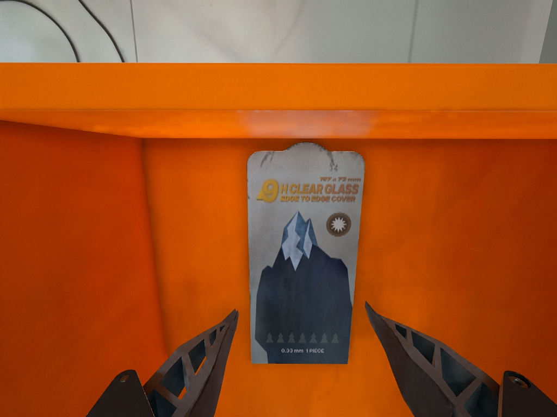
1. Which has the larger distance to the camera, the spot at pixel <149, 393> or the spot at pixel <376, 261>? Reply in plain English.
Comparing the spot at pixel <149, 393> with the spot at pixel <376, 261>, the object at greater depth is the spot at pixel <376, 261>.
2. what is distance of the screen protector package at <305, 290> to the camera
Report lengths in mm. Reply in plain English.
The screen protector package at <305, 290> is at a depth of 166 millimetres.
3. What depth does the camera see the spot at pixel <43, 190> at? Report lengths in mm. Reply in plain English.
The distance between the lens and the spot at pixel <43, 190> is 86 millimetres.
4. Give an estimate of the distance between the spot at pixel <43, 190> and the spot at pixel <22, 269>. Report lengths in mm. Reply in plain English.
The spot at pixel <43, 190> and the spot at pixel <22, 269> sit about 28 millimetres from each other.
5. Check whether the distance from the camera to the spot at pixel <498, 414> exceeds 39 millimetres.
yes
6. What's the distance to the spot at pixel <225, 326> from the camera position? Report lengths in mm. Reply in plain English.
The z-distance from the camera to the spot at pixel <225, 326> is 132 millimetres.
